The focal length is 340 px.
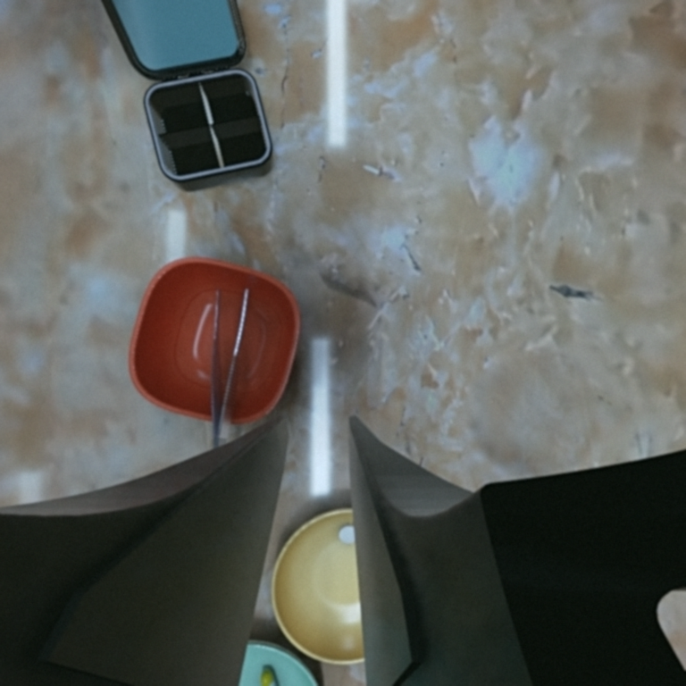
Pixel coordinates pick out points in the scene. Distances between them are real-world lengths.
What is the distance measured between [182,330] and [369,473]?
0.651 ft

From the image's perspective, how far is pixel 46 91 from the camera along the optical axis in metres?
0.227

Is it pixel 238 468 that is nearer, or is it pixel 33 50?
pixel 238 468

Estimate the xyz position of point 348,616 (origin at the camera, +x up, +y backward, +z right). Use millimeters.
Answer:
(-188, -231, 4)

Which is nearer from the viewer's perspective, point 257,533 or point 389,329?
point 257,533

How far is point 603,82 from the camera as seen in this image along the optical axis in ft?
0.837

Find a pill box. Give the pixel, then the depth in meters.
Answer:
(181, 36), 0.207 meters

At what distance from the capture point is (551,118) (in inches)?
9.91

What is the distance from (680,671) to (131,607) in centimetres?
4.6

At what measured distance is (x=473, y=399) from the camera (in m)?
0.245

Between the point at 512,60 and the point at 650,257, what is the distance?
181 millimetres

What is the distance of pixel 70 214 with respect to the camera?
0.227 meters

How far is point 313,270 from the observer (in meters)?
0.238

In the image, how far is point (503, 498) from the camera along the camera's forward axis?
0.018 meters

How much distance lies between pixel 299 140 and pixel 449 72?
0.400ft

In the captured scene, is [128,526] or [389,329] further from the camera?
[389,329]

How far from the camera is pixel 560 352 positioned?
9.84 inches

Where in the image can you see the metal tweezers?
(221, 435)

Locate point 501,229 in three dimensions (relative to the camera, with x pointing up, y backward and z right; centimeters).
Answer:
(8.4, -24.8, 11.7)
